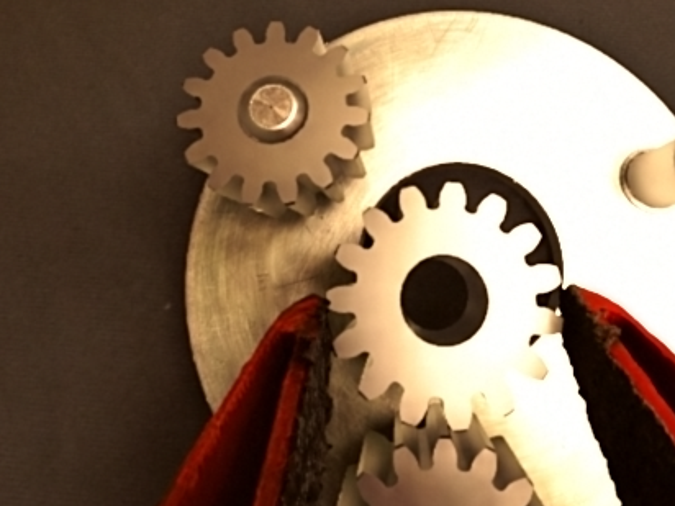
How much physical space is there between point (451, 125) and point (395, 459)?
0.252 feet

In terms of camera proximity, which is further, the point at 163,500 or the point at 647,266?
the point at 647,266

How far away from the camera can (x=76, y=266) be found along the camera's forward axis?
0.149 meters

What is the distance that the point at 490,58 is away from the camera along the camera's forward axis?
0.128 m

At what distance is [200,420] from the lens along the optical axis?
5.68 inches

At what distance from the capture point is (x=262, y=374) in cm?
8.5

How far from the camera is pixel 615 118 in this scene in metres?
0.123

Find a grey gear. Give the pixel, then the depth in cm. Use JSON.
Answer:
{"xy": [510, 328], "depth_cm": 9.1}

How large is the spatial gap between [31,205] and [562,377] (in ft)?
0.477

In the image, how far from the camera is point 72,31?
151 millimetres

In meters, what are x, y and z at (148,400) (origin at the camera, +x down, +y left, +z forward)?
(0.033, 0.045, 0.146)

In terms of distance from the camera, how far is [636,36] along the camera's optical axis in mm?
130

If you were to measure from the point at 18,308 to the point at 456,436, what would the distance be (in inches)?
4.56

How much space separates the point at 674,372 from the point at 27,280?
151 mm

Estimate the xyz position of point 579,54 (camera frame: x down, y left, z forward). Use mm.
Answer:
(-54, -66, 125)

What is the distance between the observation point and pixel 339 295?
0.095 metres
